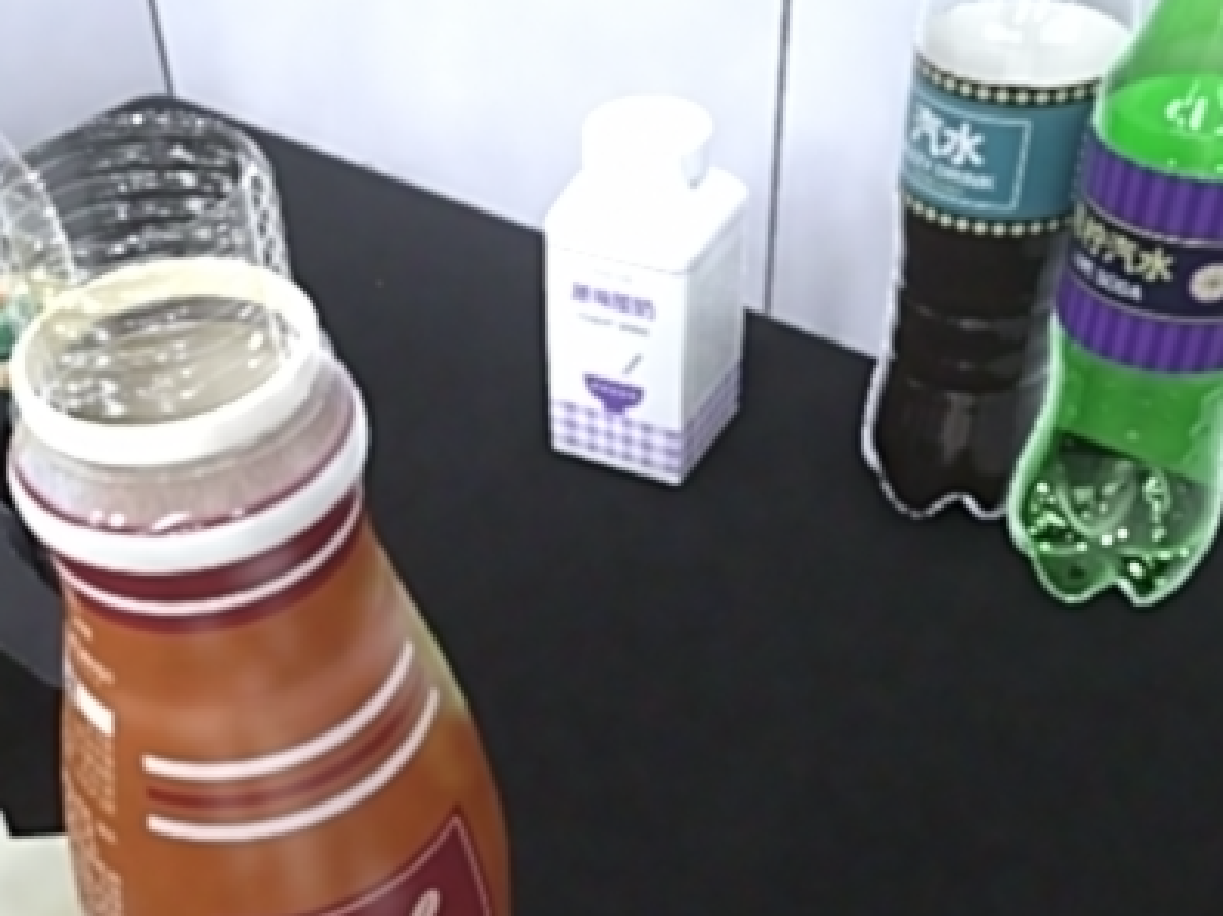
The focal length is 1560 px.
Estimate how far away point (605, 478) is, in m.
0.58
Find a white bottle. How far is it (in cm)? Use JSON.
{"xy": [633, 286], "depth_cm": 53.1}
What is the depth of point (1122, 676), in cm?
49.2
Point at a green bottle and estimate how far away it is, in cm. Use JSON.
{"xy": [1202, 242], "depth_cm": 41.4}
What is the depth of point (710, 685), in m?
0.50
